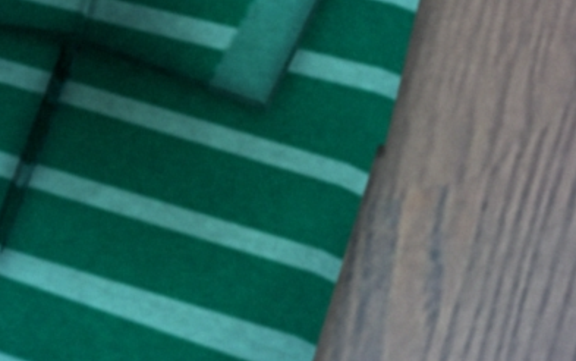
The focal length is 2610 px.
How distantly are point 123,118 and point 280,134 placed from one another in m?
0.04

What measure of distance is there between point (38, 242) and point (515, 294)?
12.5cm

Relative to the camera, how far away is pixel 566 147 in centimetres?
69.3

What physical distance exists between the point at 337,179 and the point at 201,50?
49 mm

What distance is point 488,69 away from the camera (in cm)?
69.9

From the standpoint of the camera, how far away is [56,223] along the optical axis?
0.66m

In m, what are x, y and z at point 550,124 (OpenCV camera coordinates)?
(0.070, -0.015, 0.695)

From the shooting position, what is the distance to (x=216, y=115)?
0.68 meters

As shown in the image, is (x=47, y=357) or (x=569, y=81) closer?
(x=47, y=357)

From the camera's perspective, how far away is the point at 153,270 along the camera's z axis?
0.65m

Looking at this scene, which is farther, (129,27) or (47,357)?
(129,27)

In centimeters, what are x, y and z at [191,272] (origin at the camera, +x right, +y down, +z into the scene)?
(-2.4, 2.3, 65.5)

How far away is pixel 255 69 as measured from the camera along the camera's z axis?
68.0cm

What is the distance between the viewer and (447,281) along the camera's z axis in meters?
0.68

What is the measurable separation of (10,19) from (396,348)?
132mm

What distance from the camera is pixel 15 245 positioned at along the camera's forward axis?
2.141 feet

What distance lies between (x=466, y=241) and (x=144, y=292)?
0.294ft

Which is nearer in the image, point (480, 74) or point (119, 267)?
point (119, 267)

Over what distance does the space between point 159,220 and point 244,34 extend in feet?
0.19

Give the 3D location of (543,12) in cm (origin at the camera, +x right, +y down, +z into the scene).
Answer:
(6.9, -4.5, 70.6)

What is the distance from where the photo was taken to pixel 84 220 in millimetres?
658
